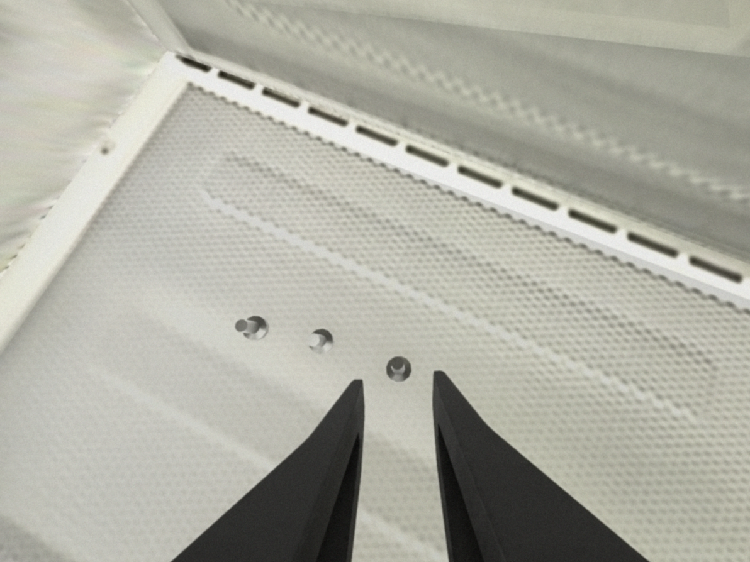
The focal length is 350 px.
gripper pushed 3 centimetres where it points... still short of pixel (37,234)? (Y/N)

Y

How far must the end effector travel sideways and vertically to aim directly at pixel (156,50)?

11.2 centimetres to the left, then 10.4 centimetres up

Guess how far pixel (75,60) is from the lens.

13.6 centimetres

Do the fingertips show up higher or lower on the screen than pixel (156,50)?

lower

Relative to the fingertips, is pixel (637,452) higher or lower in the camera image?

lower

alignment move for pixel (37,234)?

14.9 centimetres to the left, then 3.2 centimetres up

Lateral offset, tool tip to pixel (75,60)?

12.5 centimetres to the left

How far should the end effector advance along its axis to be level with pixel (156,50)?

10.8 centimetres

